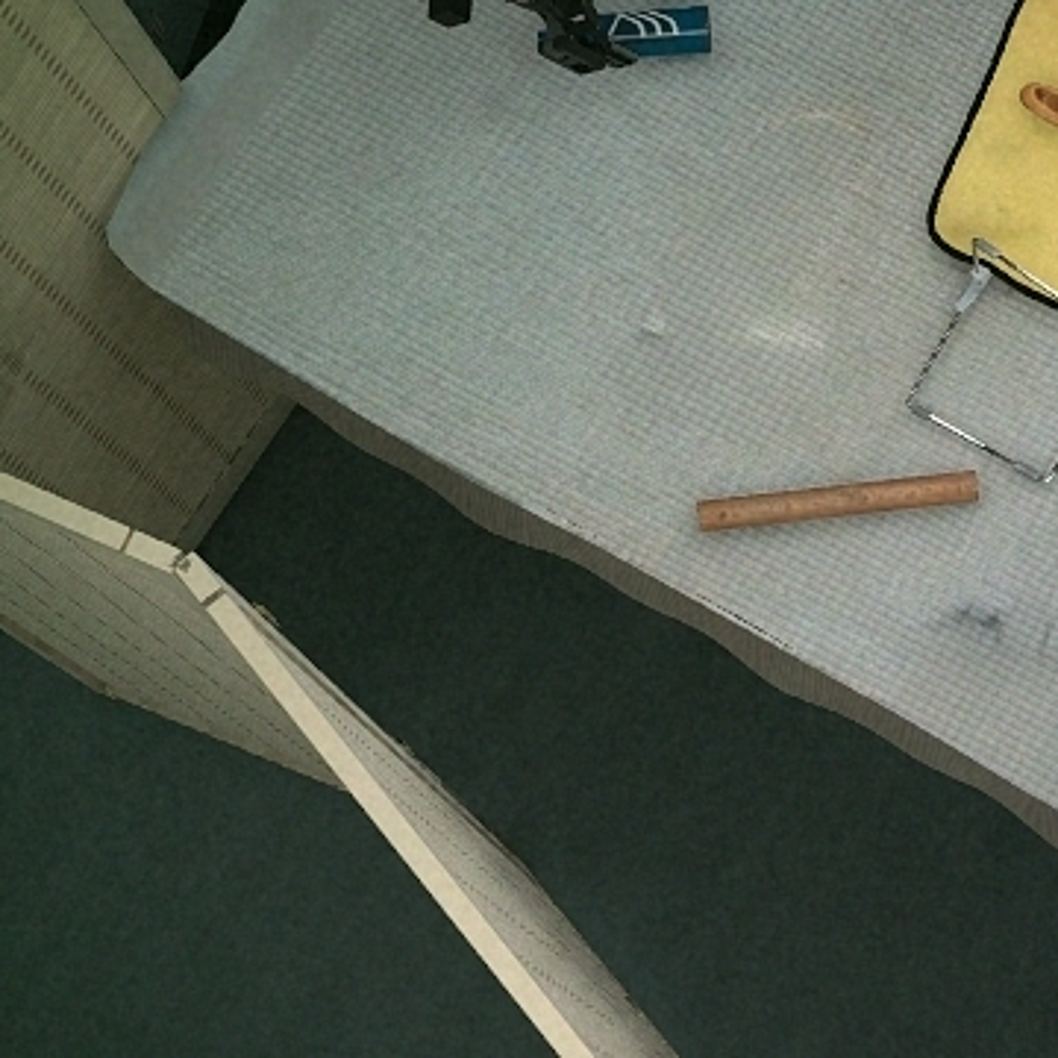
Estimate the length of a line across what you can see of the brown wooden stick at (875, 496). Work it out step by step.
Physical size ≈ 23.5 cm
Endpoints: (699, 516), (978, 485)
Size in the image = √((978 − 699)² + (516 − 485)²) = 281 px
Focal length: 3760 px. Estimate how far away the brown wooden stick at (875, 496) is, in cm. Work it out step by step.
Depth = focal length × physical size / size in the image = 3760 × 23.5 / 281 = 314.4 cm
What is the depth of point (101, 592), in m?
2.67
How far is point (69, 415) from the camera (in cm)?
338.1
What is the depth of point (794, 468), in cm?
318.1
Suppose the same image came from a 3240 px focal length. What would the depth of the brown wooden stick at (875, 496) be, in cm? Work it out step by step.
Depth = focal length × physical size / size in the image = 3240 × 23.5 / 281 = 271.0 cm
